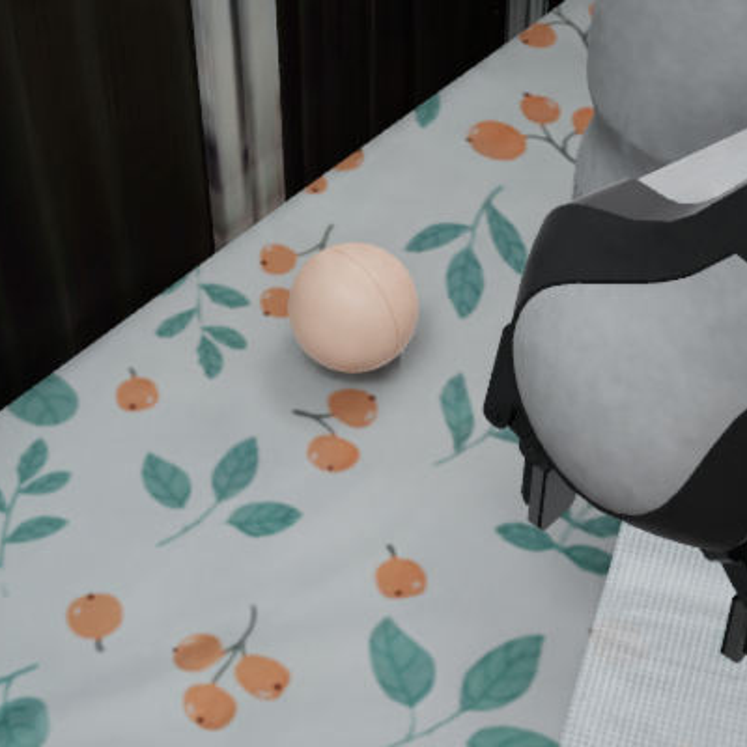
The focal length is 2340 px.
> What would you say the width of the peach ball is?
2.4 inches
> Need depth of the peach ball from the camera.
41.8 inches
